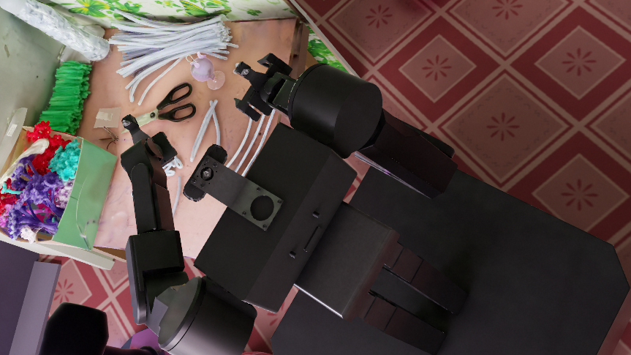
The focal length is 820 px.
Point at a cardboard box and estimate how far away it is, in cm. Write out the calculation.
Pixel: (75, 228)
Edge pixels: (68, 246), (84, 139)
Apparent span = √((84 − 68)² + (246 − 139)²) = 108 px
True span ≈ 24.9 cm
Depth = focal length × true span / apparent span = 820 × 24.9 / 108 = 189.1 cm
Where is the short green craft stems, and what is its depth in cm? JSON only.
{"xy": [65, 118], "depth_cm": 211.0}
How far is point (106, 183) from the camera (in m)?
1.995
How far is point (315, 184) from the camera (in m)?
1.230
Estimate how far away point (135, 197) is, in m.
1.681
